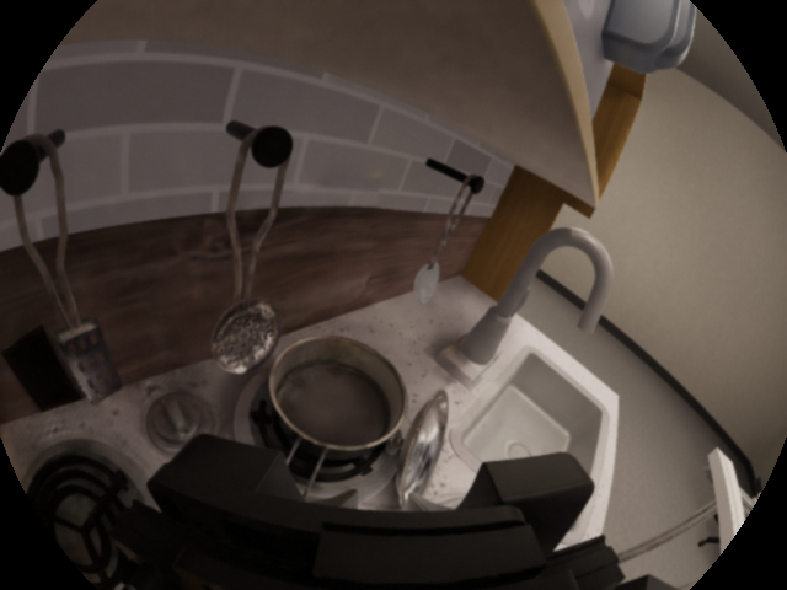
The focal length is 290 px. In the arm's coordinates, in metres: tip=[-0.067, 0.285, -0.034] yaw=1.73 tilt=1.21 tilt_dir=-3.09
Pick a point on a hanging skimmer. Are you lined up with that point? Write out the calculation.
Hanging skimmer: at (230, 219)
Where the gripper would land if it went straight down: (359, 515)
Error right in the picture ≈ -0.106 m
Error up in the picture ≈ 0.058 m
Picture right, in the arm's axes = (cos(yaw), sin(yaw)) = (cos(1.73), sin(1.73)) = (-0.159, 0.987)
Picture up, in the arm's axes = (-sin(yaw), cos(yaw)) = (-0.987, -0.159)
Move = error right · picture right + error up · picture up = -0.106 · (-0.159, 0.987) + 0.058 · (-0.987, -0.159) = (-0.040, -0.114) m
Goal = tip + move = (-0.067, 0.285) + (-0.040, -0.114) = (-0.107, 0.171) m
Distance to move = √((-0.040)² + (-0.114)²) = 0.121 m
Lined up (within 0.02 m)? 0.121 ≥ 0.02, so no
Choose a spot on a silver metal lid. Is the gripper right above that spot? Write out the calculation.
Silver metal lid: at (417, 464)
Where the gripper would land if it went straight down: (359, 515)
Error right in the picture ≈ 0.037 m
Error up in the picture ≈ 0.043 m
Picture right, in the arm's axes = (cos(yaw), sin(yaw)) = (cos(1.73), sin(1.73)) = (-0.159, 0.987)
Picture up, in the arm's axes = (-sin(yaw), cos(yaw)) = (-0.987, -0.159)
Move = error right · picture right + error up · picture up = 0.037 · (-0.159, 0.987) + 0.043 · (-0.987, -0.159) = (-0.048, 0.030) m
Goal = tip + move = (-0.067, 0.285) + (-0.048, 0.030) = (-0.115, 0.315) m
Distance to move = √((-0.048)² + 0.030²) = 0.057 m
Lined up (within 0.02 m)? 0.057 ≥ 0.02, so no
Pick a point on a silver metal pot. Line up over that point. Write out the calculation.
Silver metal pot: at (322, 391)
Where the gripper would land if it went straight down: (359, 515)
Error right in the picture ≈ -0.043 m
Error up in the picture ≈ 0.085 m
Picture right, in the arm's axes = (cos(yaw), sin(yaw)) = (cos(1.73), sin(1.73)) = (-0.159, 0.987)
Picture up, in the arm's axes = (-sin(yaw), cos(yaw)) = (-0.987, -0.159)
Move = error right · picture right + error up · picture up = -0.043 · (-0.159, 0.987) + 0.085 · (-0.987, -0.159) = (-0.077, -0.056) m
Goal = tip + move = (-0.067, 0.285) + (-0.077, -0.056) = (-0.144, 0.229) m
Distance to move = √((-0.077)² + (-0.056)²) = 0.095 m
Already lined up (within 0.02 m)? 0.095 ≥ 0.02, so no
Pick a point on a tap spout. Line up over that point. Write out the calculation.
Tap spout: at (593, 250)
Where the gripper would land if it went straight down: (359, 515)
Error right in the picture ≈ 0.145 m
Error up in the picture ≈ 0.158 m
Picture right, in the arm's axes = (cos(yaw), sin(yaw)) = (cos(1.73), sin(1.73)) = (-0.159, 0.987)
Picture up, in the arm's axes = (-sin(yaw), cos(yaw)) = (-0.987, -0.159)
Move = error right · picture right + error up · picture up = 0.145 · (-0.159, 0.987) + 0.158 · (-0.987, -0.159) = (-0.179, 0.118) m
Goal = tip + move = (-0.067, 0.285) + (-0.179, 0.118) = (-0.246, 0.403) m
Distance to move = √((-0.179)² + 0.118²) = 0.214 m
Already lined up (within 0.02 m)? 0.214 ≥ 0.02, so no
